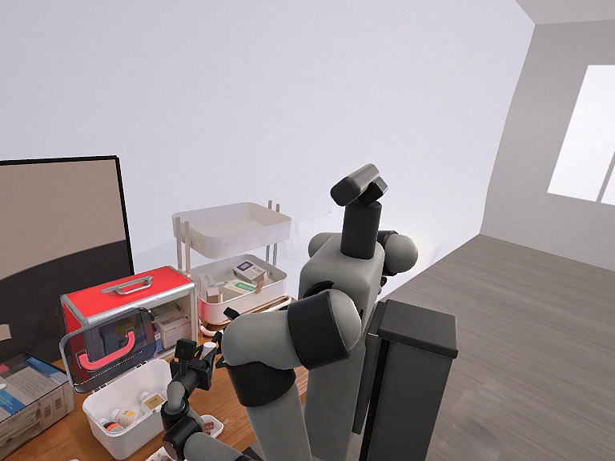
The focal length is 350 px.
Operator: Estimate depth: the spot at x=101, y=316.
A: 1409 mm B: 949 mm
Robot: B
Operator: distance camera the rectangular box at pixel x=66, y=396
A: 453 mm B: 914 mm
Robot: B
Operator: Does the spot at x=447, y=322 appear deeper in the image than the large carton at pixel x=11, y=400?
A: Yes B: No
Robot: B
